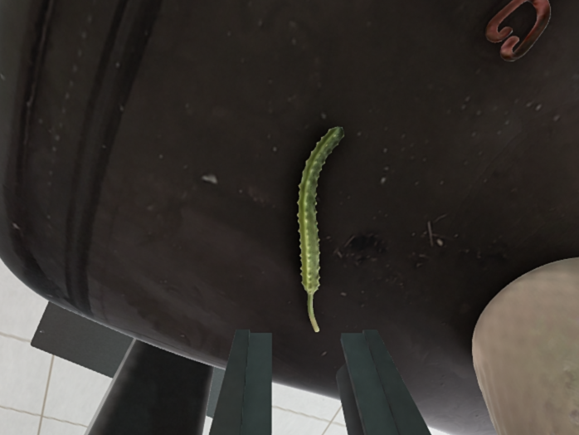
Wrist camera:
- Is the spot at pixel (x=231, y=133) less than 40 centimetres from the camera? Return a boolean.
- True
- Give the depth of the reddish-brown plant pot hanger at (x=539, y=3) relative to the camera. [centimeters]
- In camera coordinates, the reddish-brown plant pot hanger at (x=539, y=3) has a depth of 14.9 centimetres.
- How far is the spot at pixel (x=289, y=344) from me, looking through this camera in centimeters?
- Looking through the camera, the spot at pixel (x=289, y=344) is about 21.7 centimetres away.
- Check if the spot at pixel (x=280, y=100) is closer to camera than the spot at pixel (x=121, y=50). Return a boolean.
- False
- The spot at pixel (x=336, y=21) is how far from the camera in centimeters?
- The picture puts the spot at pixel (x=336, y=21) at a depth of 15.4 centimetres.
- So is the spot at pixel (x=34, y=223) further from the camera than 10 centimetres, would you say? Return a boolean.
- True
